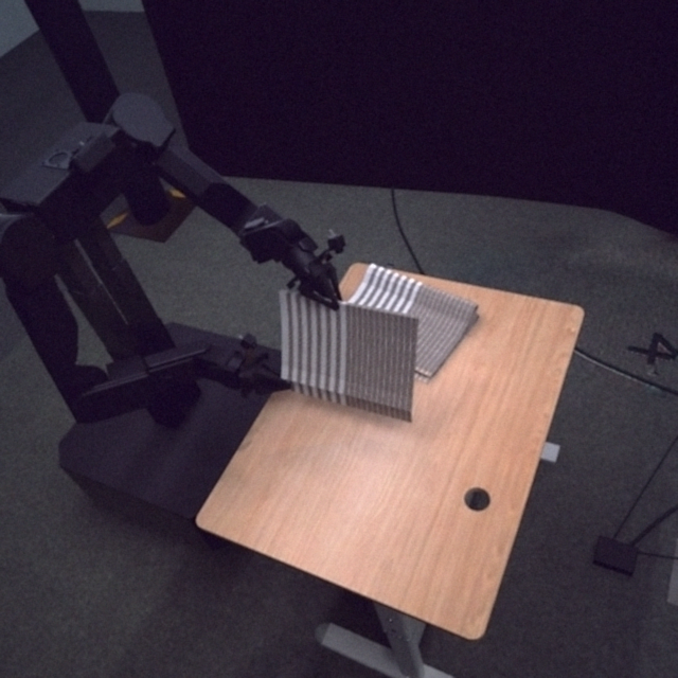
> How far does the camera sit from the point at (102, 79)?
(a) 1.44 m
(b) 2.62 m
(b) 2.62 m
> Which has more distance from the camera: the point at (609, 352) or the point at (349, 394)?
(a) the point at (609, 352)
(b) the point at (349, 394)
(a) the point at (609, 352)
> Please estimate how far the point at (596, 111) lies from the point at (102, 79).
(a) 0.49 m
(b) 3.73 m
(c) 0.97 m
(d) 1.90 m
(d) 1.90 m
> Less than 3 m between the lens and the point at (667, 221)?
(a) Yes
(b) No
(a) Yes
